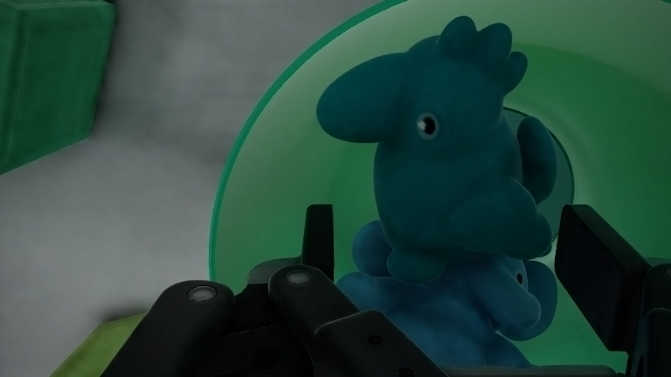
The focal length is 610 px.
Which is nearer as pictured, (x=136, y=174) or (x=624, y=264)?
(x=624, y=264)

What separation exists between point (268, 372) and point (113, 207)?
0.15 m

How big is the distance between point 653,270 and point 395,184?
0.07m

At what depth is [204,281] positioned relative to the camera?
0.390ft

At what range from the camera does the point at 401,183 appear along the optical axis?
0.560 feet

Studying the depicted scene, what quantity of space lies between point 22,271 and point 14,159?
0.09m

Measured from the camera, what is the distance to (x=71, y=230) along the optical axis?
0.26m

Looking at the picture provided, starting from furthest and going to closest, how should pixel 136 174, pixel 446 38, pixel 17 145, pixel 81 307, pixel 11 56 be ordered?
pixel 81 307 > pixel 136 174 > pixel 17 145 > pixel 11 56 > pixel 446 38

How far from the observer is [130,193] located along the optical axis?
0.24 m

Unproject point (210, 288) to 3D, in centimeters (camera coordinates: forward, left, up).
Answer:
(11.6, 2.4, -1.9)

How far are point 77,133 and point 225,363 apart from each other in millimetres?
147

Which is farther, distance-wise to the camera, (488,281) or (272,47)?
(272,47)

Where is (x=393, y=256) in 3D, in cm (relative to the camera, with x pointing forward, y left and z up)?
(18.5, -1.8, -2.1)

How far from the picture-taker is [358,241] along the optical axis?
0.697ft

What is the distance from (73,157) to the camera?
0.24 meters

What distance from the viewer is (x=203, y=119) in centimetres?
23.0

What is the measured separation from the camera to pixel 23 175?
0.25 m
